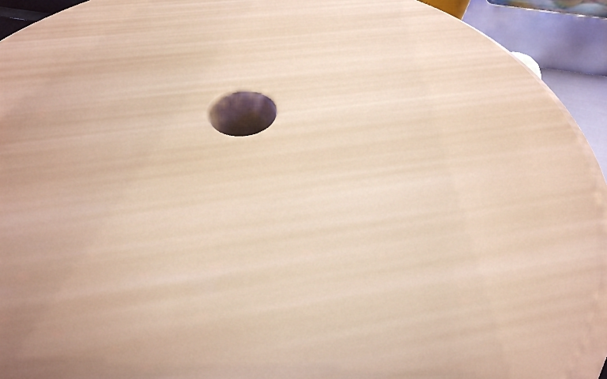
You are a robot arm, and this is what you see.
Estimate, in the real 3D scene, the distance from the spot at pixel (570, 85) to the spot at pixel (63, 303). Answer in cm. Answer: 36.6
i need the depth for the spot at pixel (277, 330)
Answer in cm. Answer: 3.4
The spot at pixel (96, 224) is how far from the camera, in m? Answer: 0.041
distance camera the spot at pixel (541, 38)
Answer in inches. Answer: 11.0
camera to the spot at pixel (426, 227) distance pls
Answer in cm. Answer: 4.1
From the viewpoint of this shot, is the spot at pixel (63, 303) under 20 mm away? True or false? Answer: false
